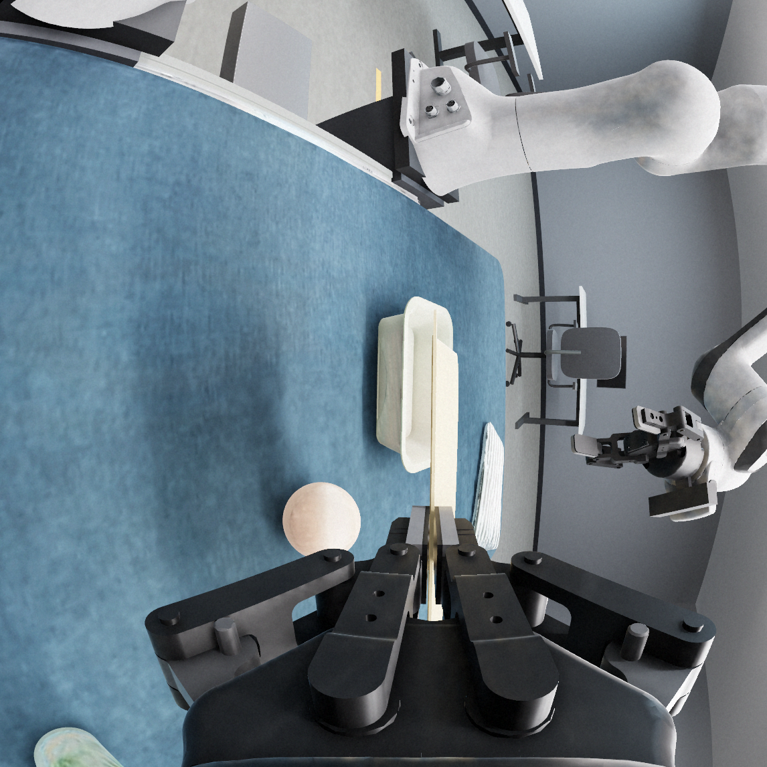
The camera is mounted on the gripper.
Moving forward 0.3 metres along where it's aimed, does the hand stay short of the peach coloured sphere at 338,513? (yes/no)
No
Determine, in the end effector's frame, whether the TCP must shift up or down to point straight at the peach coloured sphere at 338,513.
down
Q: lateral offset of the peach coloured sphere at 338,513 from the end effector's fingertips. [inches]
2.7 left
